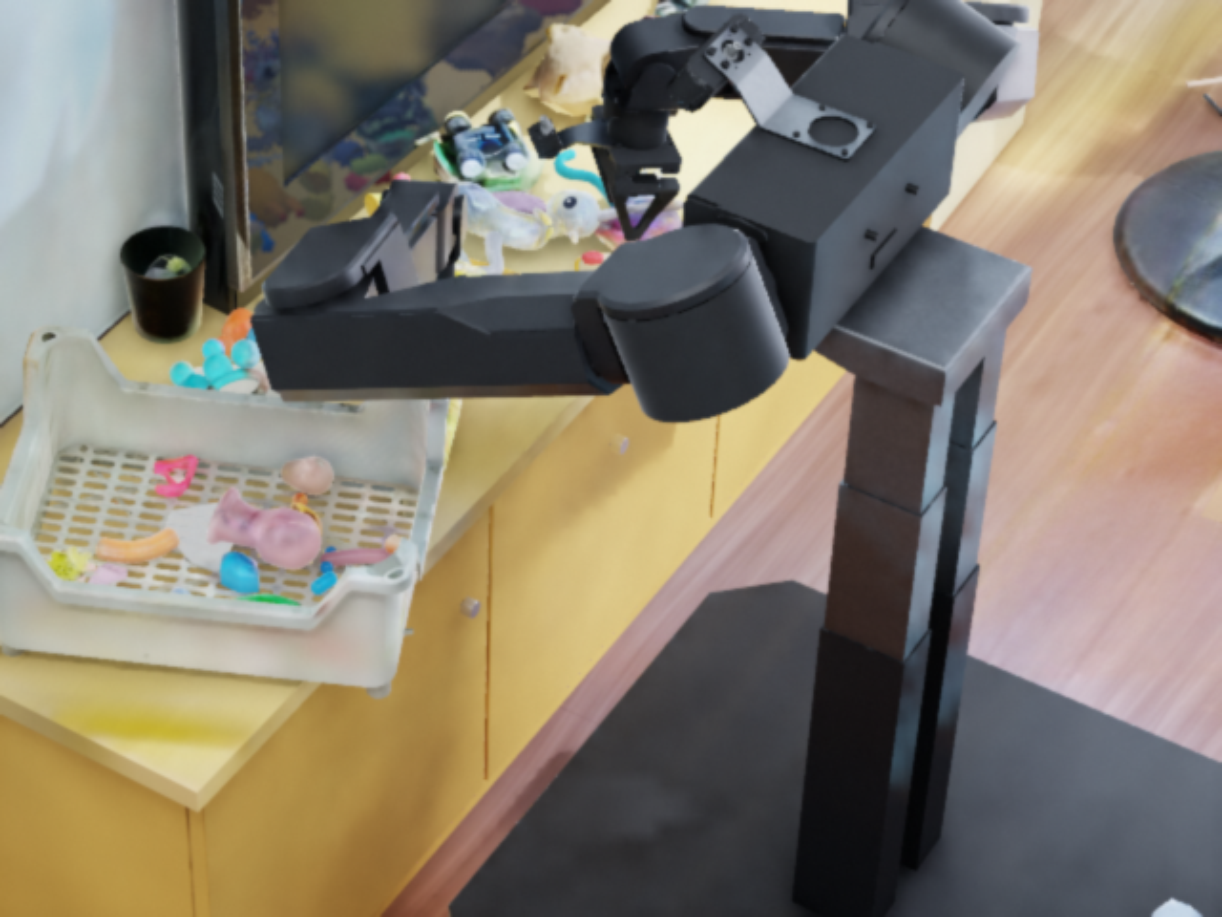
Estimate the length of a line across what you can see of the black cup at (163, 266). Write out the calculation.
Physical size ~ 11.3 cm
Endpoints: (163, 225), (163, 343)
Size in pixels = 343 - 225 = 118 px
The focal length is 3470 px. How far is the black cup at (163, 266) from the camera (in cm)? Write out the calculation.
Distance from the camera = focal length * physical size / size in pixels = 3470 * 11.3 / 118 = 332.3 cm
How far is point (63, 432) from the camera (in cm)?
314.8
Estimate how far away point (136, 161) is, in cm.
327.8
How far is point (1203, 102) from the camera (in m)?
4.53
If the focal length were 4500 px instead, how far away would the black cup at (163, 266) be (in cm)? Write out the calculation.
Distance from the camera = focal length * physical size / size in pixels = 4500 * 11.3 / 118 = 430.9 cm
